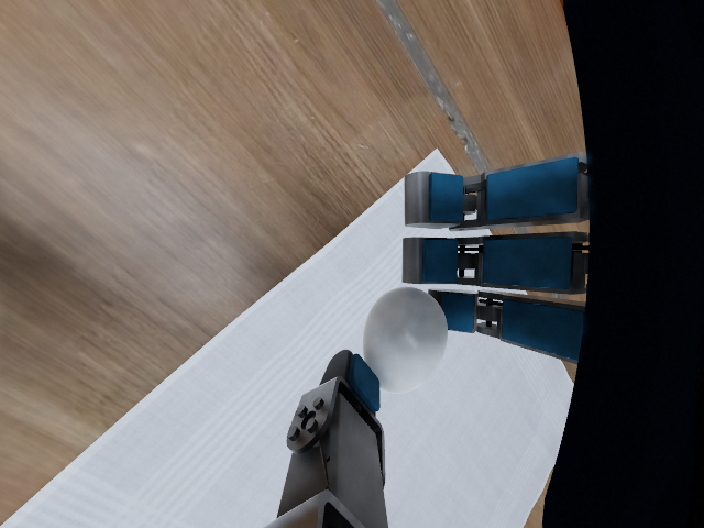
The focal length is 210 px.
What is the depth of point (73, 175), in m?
0.110
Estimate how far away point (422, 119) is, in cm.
19.3
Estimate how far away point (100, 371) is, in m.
0.114
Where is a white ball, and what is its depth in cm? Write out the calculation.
Location: (393, 340)
Edge pixels: (404, 287), (404, 392)
Apparent size = 392 - 287 = 105 px
Real size ~ 5.4 cm
Distance = focal length * real size / apparent size = 210 * 5.4 / 105 = 10.8 cm
